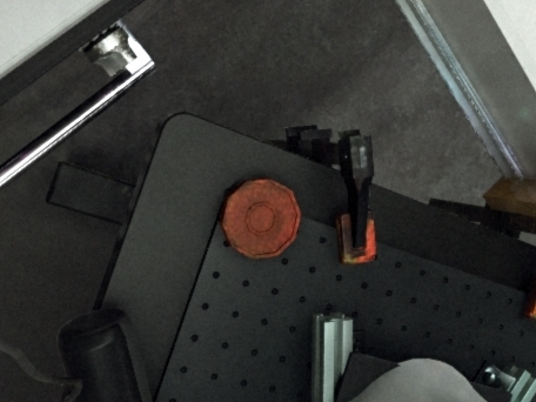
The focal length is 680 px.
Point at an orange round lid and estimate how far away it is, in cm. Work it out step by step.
Pixel: (272, 222)
Endpoints: (225, 197), (294, 238)
Size in the image = sqrt((294 - 225)**2 + (238 - 197)**2) = 80 px
True size ~ 6.5 cm
Depth = focal length * true size / size in the image = 680 * 6.5 / 80 = 55.2 cm
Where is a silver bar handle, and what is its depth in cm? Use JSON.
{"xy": [141, 69], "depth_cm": 63.9}
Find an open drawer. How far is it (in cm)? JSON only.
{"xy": [531, 19], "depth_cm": 65.3}
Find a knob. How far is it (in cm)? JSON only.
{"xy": [112, 47], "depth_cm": 52.5}
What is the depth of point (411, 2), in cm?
58.5
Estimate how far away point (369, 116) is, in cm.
139.2
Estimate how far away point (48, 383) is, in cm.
119.9
